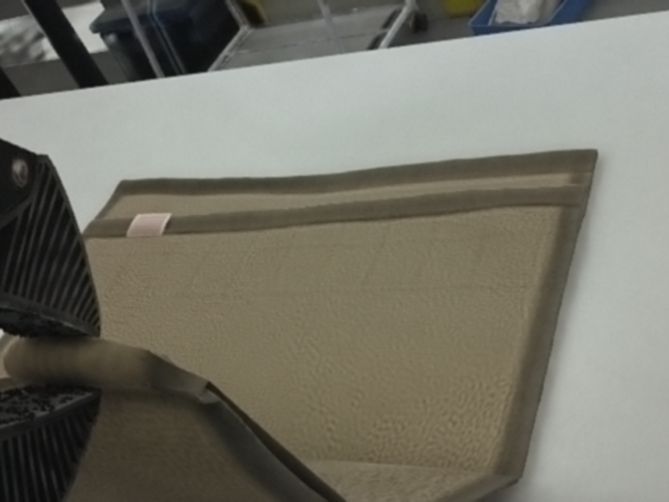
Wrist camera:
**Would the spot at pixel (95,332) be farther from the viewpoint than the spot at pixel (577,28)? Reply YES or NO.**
NO.

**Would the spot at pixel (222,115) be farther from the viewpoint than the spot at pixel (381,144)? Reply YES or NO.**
YES.

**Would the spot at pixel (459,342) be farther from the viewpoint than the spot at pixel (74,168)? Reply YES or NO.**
NO.

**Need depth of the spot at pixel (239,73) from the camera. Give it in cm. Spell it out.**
Seventy-two centimetres.

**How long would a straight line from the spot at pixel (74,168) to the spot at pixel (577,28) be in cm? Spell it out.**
Thirty-seven centimetres.

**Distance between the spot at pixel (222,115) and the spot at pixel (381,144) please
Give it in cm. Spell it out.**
Sixteen centimetres.

